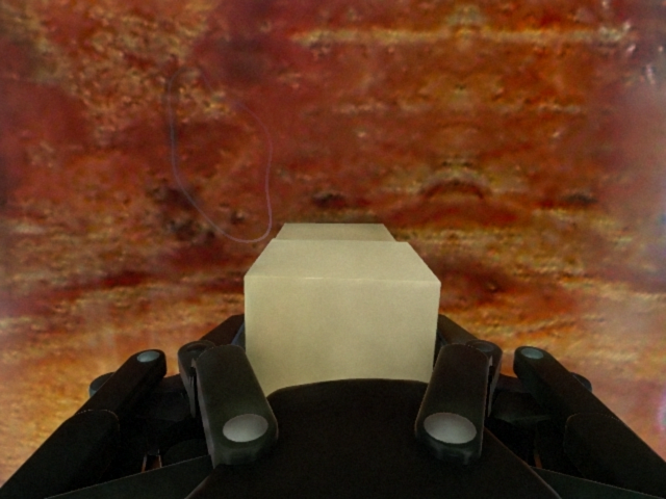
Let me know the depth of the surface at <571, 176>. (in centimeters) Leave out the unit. 24.4
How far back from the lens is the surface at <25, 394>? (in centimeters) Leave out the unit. 27.6
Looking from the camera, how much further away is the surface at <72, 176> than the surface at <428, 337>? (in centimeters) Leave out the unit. 11.3
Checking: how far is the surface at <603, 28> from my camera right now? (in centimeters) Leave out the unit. 22.7
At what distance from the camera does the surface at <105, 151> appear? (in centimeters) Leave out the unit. 24.1
